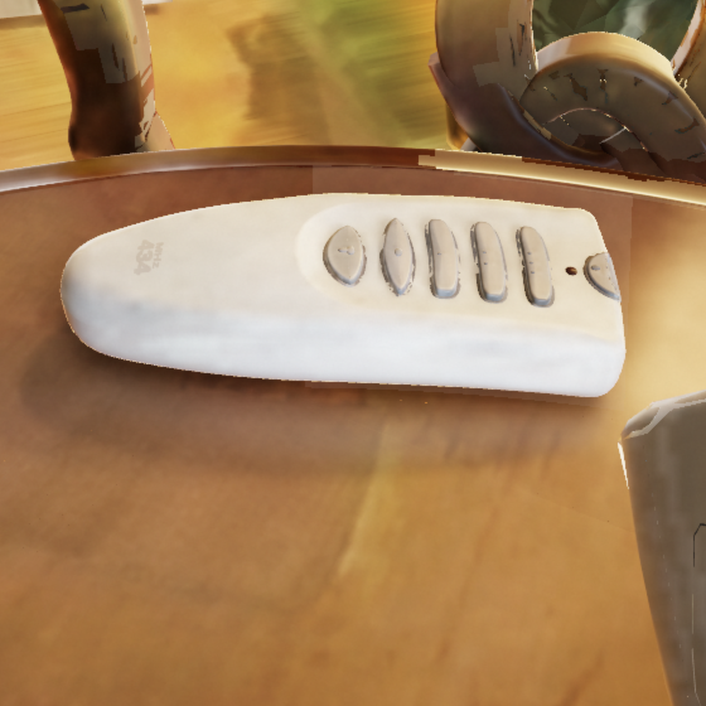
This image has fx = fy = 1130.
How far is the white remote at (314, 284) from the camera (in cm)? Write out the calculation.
Actual size ≈ 12.9 cm
Opposite edges: (63, 270), (621, 302)
Size in pixels = √((621 − 63)² + (302 − 270)²) = 559 px
Distance from the camera = focal length × actual size / size in pixels = 1130 × 12.9 / 559 = 26.1 cm
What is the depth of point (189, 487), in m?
0.248
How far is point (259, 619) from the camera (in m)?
0.227
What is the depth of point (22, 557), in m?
0.237
